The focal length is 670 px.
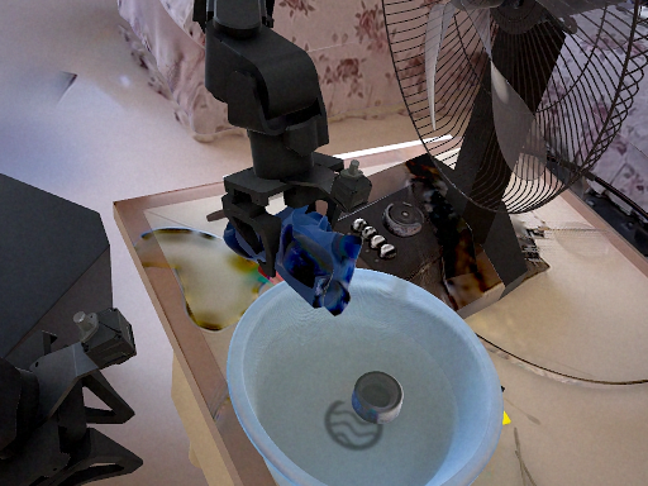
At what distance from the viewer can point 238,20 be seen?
1.945 feet

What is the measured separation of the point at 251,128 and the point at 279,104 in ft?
0.11

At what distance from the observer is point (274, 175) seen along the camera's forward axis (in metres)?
0.61

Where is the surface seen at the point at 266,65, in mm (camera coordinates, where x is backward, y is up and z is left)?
(-565, 151, 49)

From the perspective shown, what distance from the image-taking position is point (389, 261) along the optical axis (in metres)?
0.85

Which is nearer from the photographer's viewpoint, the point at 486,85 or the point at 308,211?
the point at 308,211

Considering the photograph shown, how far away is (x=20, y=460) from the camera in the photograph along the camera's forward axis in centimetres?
41.6

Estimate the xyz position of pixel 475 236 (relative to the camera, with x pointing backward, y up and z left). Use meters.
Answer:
(-0.942, 0.010, -0.214)

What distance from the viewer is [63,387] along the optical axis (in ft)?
1.36

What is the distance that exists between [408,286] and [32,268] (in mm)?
662

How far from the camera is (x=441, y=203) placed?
0.92 metres

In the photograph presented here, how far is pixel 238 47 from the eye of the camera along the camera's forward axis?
1.900ft

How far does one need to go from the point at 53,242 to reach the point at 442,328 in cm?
72.1

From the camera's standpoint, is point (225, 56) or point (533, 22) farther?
point (533, 22)

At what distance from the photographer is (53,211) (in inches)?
46.87

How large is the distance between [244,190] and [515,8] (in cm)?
34.8

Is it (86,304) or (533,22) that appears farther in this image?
(86,304)
